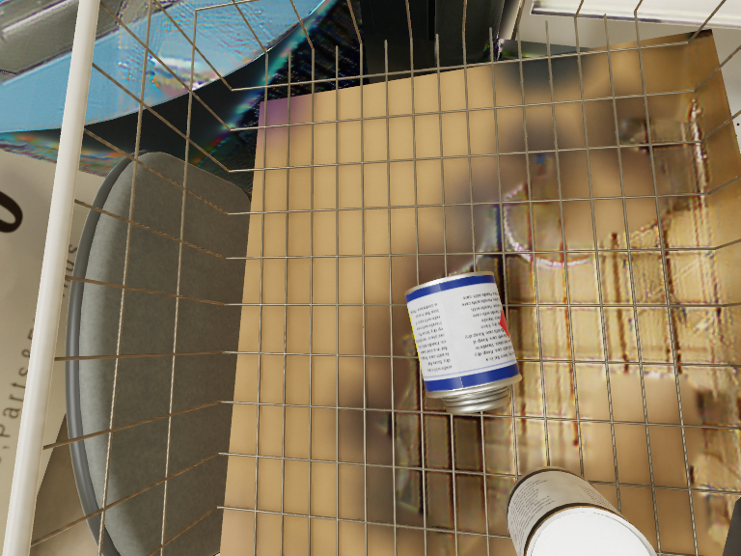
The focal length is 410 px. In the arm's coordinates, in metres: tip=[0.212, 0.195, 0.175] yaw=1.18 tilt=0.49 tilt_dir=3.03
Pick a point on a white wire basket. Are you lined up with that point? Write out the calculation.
White wire basket: pixel (19, 501)
Where the gripper would land: (413, 391)
Offset right in the picture ≈ -0.187 m
Offset up in the picture ≈ -0.045 m
Picture right, in the arm's axes = (cos(yaw), sin(yaw)) = (cos(1.18), sin(1.18)) = (0.381, 0.925)
Picture up, in the arm's axes = (-sin(yaw), cos(yaw)) = (-0.925, 0.381)
Move = offset right * picture right + offset up * picture up = -0.187 * (0.381, 0.925) + (-0.045) * (-0.925, 0.381) = (-0.030, -0.190) m
New position = tip + move = (0.212, 0.195) + (-0.030, -0.190) = (0.182, 0.005) m
Length of the move = sqrt((-0.030)^2 + (-0.190)^2) = 0.192 m
Lined up (within 0.02 m)? 0.192 >= 0.02, so no
